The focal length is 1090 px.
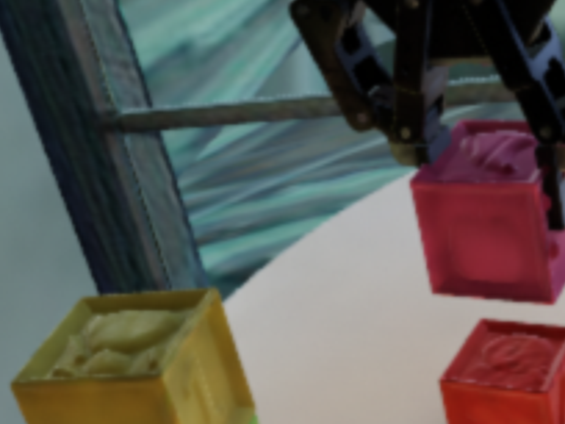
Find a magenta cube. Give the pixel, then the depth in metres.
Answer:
(502, 234), 0.415 metres

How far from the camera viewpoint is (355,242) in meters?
0.753

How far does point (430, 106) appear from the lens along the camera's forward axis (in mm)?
438

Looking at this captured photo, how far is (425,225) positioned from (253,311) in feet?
0.932

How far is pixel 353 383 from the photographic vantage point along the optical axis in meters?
0.598

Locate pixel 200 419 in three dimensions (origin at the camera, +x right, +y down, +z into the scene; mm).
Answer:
(-27, 70, 368)

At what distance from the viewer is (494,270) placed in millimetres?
425

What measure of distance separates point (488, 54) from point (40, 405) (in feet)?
0.638

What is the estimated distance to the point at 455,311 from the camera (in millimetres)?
639

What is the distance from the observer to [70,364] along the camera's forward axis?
1.194 ft

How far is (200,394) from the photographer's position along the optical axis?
0.368 metres

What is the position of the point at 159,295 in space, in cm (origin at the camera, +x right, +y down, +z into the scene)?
(-4.3, 2.9, 38.7)

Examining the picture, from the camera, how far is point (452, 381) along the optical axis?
485 millimetres
